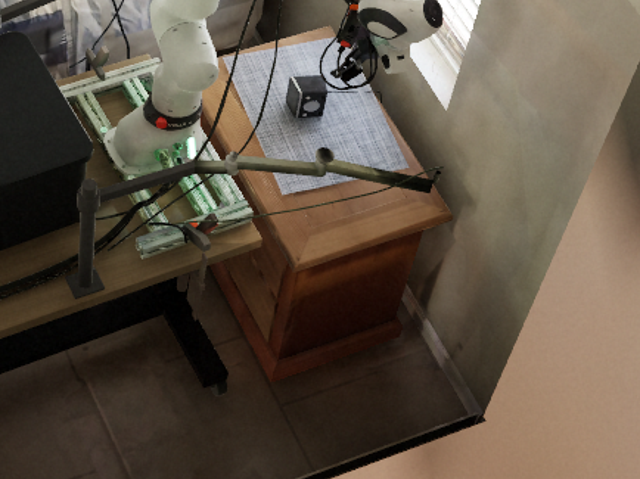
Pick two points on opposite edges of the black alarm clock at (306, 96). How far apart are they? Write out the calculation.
Real span ≈ 10.8 cm
Edge pixels: (306, 75), (306, 117)
Apparent span = 117 − 75 = 42 px
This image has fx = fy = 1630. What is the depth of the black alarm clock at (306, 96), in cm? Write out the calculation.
Distance = focal length × real span / apparent span = 1630 × 10.8 / 42 = 419.1 cm
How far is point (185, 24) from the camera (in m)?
3.45
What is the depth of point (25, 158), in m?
3.41
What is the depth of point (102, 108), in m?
3.85
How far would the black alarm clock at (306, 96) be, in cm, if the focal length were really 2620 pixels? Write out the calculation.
Distance = focal length × real span / apparent span = 2620 × 10.8 / 42 = 673.7 cm
